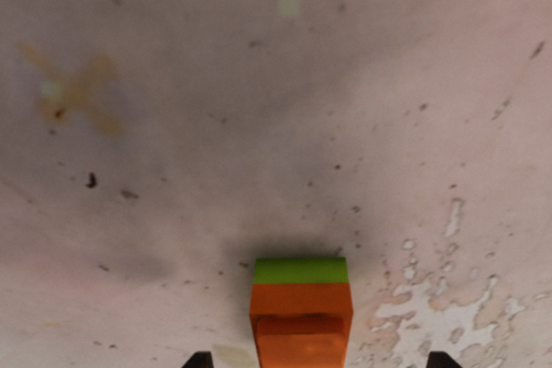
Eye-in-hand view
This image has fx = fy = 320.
Query: By how much, and which way, is the spot at pixel (242, 305) off to the side of the gripper? Reply in plain English.
Result: Best guess: 1.1 inches to the left.
Query: lateral/vertical alignment correction for the spot at pixel (12, 299)
Reply in plain English.
Result: Approximately 4.5 inches to the left and 0.1 inches up.
Query: Robot, how far forward along the gripper's axis is the spot at pixel (242, 305) from your fingertips? Reply in plain English.
Result: Still 1.1 inches.
Query: How far do I shift left or right to line up with the spot at pixel (414, 332)? Reply in plain English.
Result: Just about 1.7 inches to the right.
Query: Along the gripper's pointing direction, would the spot at pixel (12, 299) lie beyond a 0.5 inches advance?
Result: yep
Query: How far does the hand need to go straight ahead to be even with the spot at pixel (414, 332)? Reply in plain English.
Result: Something like 1.4 inches.
